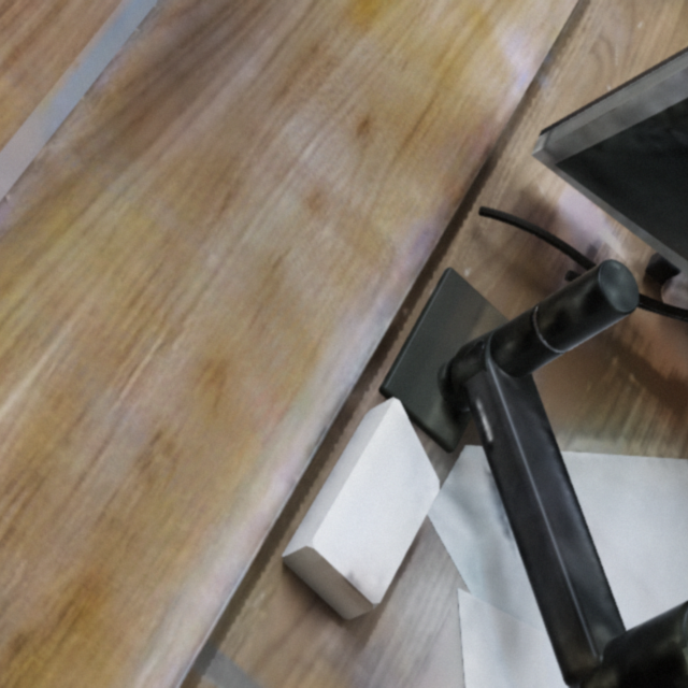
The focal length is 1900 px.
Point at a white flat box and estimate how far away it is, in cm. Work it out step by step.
Position in the image: (375, 535)
Endpoints: (325, 481), (415, 535)
Apparent size = sqrt((415 - 325)**2 + (535 - 481)**2) = 105 px
Physical size ~ 6.7 cm
Depth = focal length * physical size / apparent size = 1900 * 6.7 / 105 = 121.2 cm
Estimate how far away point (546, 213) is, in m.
1.454
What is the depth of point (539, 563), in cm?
121.5
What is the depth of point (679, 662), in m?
1.122
